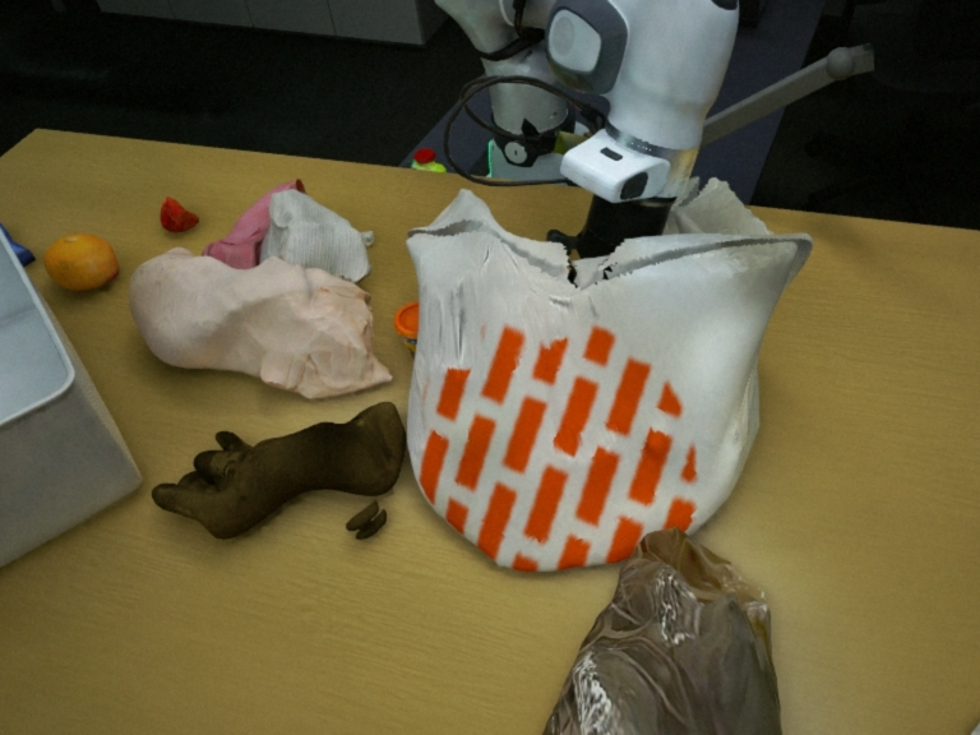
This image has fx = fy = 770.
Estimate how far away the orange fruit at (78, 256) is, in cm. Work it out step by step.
Physical size ≈ 6.9 cm
Edge pixels: (71, 235), (89, 289)
Size in pixels = √((89 - 71)² + (289 - 235)²) = 57 px
Distance = focal length × physical size / size in pixels = 770 × 6.9 / 57 = 93.2 cm
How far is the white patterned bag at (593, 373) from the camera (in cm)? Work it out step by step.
Physical size ≈ 31.3 cm
Edge pixels: (412, 375), (757, 373)
Size in pixels = √((757 - 412)² + (375 - 373)²) = 345 px
Distance = focal length × physical size / size in pixels = 770 × 31.3 / 345 = 69.9 cm
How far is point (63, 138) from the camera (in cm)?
120.6
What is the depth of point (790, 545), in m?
0.688
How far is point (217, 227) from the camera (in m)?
1.036
